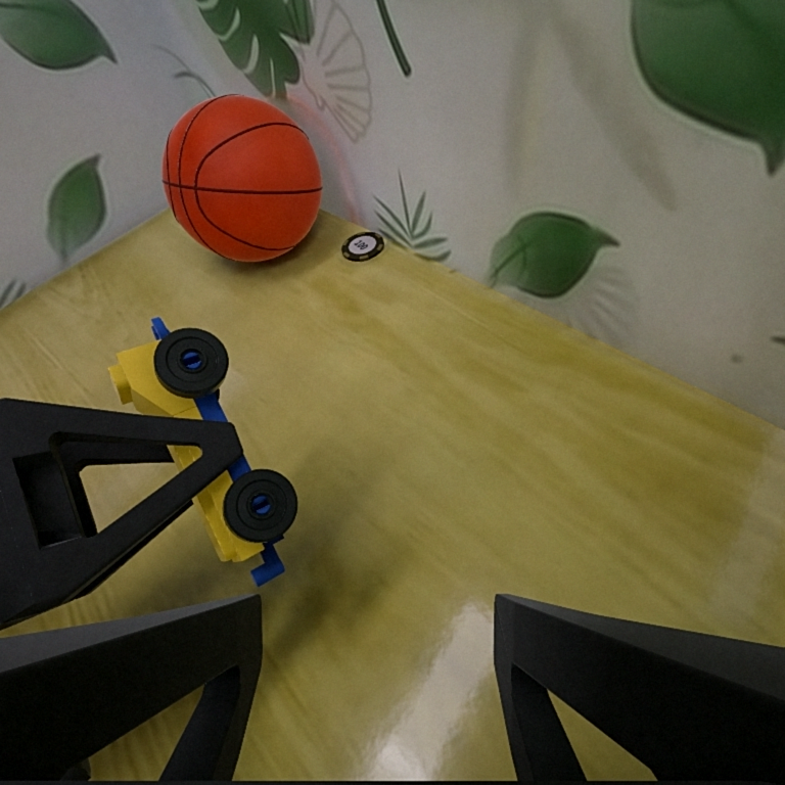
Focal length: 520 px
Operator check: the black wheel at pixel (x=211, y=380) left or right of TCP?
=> left
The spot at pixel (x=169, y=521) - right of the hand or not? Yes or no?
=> No.
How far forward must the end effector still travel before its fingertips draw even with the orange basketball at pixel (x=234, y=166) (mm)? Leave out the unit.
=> 298
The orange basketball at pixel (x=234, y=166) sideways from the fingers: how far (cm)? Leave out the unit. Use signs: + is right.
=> -11.4
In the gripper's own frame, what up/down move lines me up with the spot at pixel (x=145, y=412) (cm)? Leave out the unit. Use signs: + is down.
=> -2.7
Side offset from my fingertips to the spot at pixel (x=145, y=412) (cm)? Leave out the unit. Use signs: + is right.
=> -10.2
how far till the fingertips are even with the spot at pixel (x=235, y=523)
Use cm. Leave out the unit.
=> 8.7
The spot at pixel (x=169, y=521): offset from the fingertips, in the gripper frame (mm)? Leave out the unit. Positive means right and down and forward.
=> [-92, 19, 116]
